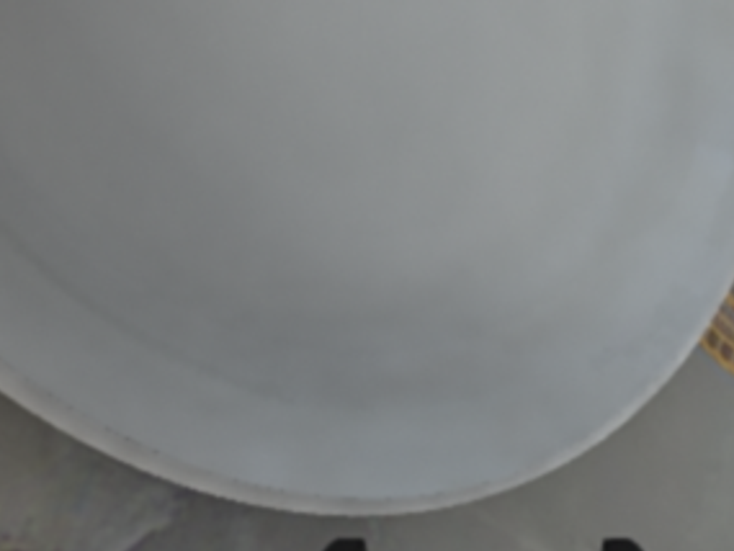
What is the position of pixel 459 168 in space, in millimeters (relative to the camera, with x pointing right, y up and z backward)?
(17, 19, -194)

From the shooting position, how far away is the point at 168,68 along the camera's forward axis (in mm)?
168

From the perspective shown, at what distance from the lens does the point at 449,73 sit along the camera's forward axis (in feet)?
0.637

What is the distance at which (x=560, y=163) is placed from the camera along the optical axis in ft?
0.674

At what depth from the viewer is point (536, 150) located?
20.3cm

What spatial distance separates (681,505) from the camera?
230 mm

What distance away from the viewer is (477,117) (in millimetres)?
197

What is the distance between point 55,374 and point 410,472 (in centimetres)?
5.4

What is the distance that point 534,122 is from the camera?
20.3 centimetres

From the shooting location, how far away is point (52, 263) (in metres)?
0.153

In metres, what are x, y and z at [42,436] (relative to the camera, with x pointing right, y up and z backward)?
(-0.048, -0.024, -0.163)

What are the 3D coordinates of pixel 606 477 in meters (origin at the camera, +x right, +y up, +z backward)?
(0.052, -0.044, -0.219)

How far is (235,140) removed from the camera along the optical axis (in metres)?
0.172
